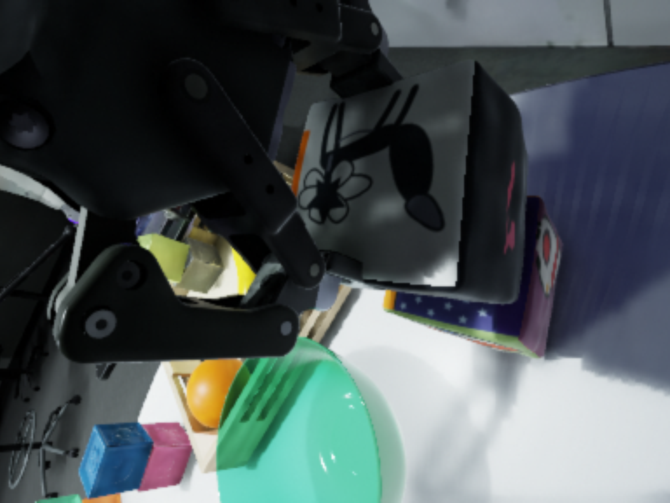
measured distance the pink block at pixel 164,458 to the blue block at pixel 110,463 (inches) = 2.4
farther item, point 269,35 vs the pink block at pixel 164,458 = pink block at pixel 164,458
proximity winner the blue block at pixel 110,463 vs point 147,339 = point 147,339
